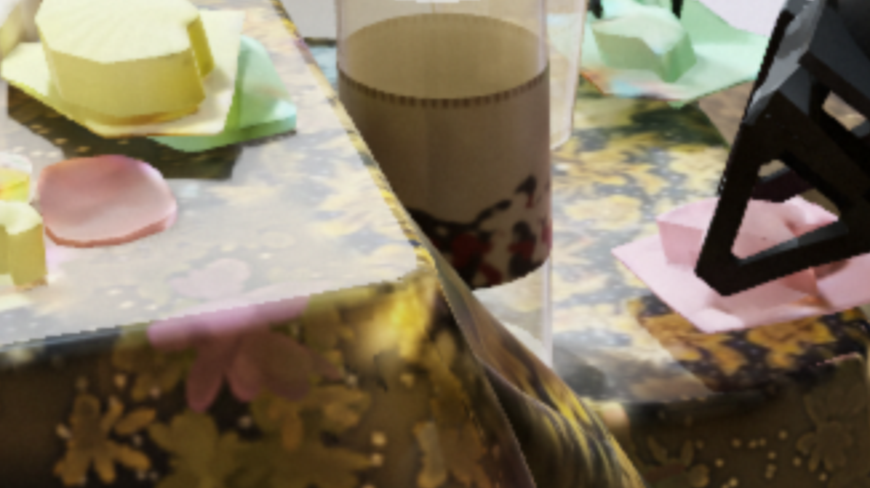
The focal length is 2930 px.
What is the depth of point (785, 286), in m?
1.016
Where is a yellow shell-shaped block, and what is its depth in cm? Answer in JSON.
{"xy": [140, 25], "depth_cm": 89.5}
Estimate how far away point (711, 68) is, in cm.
119.0
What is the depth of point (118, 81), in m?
0.887
